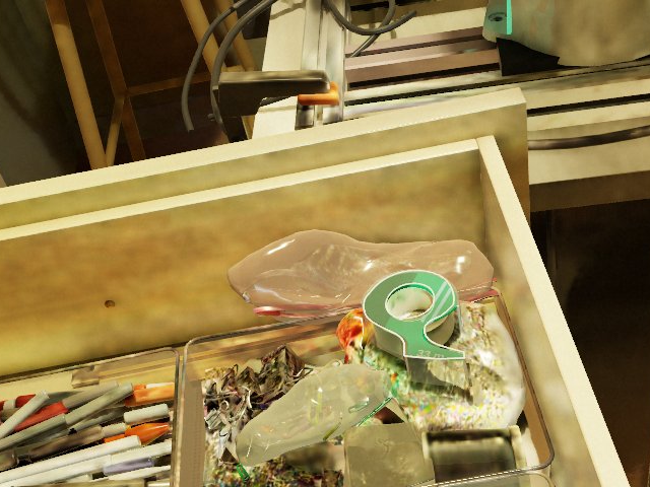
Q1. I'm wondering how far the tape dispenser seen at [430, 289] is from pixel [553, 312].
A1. 113 millimetres

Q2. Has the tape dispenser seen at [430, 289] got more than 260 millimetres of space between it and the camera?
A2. Yes

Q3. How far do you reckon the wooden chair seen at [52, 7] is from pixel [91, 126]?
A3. 238 millimetres

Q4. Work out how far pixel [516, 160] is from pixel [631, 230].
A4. 198 millimetres

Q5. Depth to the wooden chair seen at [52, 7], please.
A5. 1557 millimetres

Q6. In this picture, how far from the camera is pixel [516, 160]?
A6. 635 millimetres

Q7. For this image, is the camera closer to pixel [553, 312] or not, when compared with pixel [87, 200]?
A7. Yes

